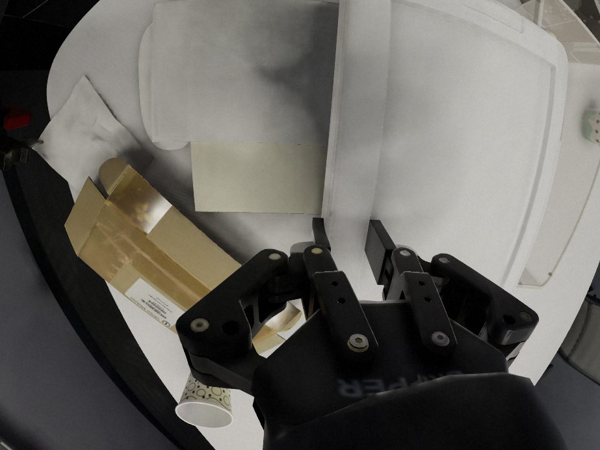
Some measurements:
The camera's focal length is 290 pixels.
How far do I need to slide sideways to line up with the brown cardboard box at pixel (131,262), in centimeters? Left: 21.3 cm.
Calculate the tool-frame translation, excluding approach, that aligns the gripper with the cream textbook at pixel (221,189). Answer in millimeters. Left: 103 mm / down: 12 mm.
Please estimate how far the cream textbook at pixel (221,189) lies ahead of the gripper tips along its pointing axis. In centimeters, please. 11.6 cm.
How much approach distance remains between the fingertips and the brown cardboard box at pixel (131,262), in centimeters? 8.9 cm.
